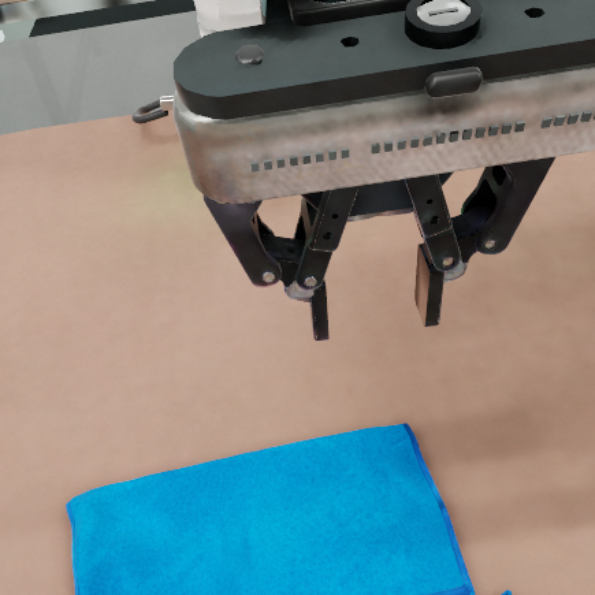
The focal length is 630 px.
Assess if the blue towel at [160, 588] is at a larger distance from the camera than point [54, 234].
No
How far is it from point [86, 241] over to the blue towel at [160, 588]? Roughly is fine.
About 45 cm
How much distance separates the camera from point [226, 308]? Roughly is fine.
About 67 cm
depth of point [318, 375]
Roughly is fine.
About 60 cm
What's the distance to point [233, 478] from the camera position? Roughly is fine.
About 52 cm
Out of point [86, 241] and point [286, 144], which is closer in?
Point [286, 144]
How far away from the viewer does point [26, 521] sit? Roughly is fine.
About 51 cm
